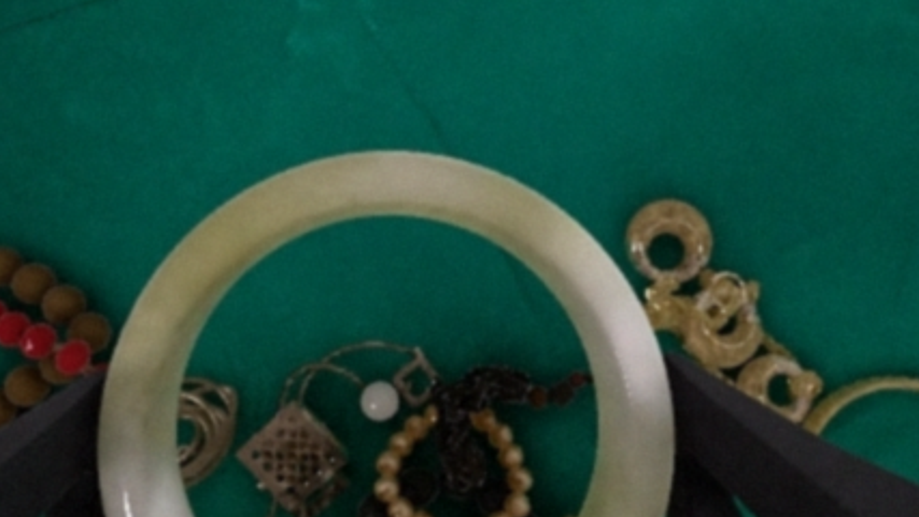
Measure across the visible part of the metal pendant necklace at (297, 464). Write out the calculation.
Physical size: about 2.4 cm
Edge pixels: (269, 491), (331, 432)
Size in pixels = sqrt((331 - 269)^2 + (491 - 432)^2) = 86 px
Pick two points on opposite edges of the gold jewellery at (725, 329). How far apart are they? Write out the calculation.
Physical size: about 7.9 cm
Edge pixels: (632, 218), (801, 419)
Size in pixels = sqrt((801 - 632)^2 + (419 - 218)^2) = 263 px
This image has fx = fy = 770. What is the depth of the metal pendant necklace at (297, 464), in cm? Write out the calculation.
Distance from the camera = focal length * physical size / size in pixels = 770 * 2.4 / 86 = 21.5 cm
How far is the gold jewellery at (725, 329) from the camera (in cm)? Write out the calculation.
Distance from the camera = focal length * physical size / size in pixels = 770 * 7.9 / 263 = 23.1 cm
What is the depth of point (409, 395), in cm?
23.8
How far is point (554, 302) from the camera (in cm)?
24.5
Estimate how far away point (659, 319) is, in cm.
24.2
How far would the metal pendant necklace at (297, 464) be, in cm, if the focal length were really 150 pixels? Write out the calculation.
Distance from the camera = focal length * physical size / size in pixels = 150 * 2.4 / 86 = 4.2 cm
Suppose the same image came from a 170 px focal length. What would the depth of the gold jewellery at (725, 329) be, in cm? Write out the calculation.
Distance from the camera = focal length * physical size / size in pixels = 170 * 7.9 / 263 = 5.1 cm
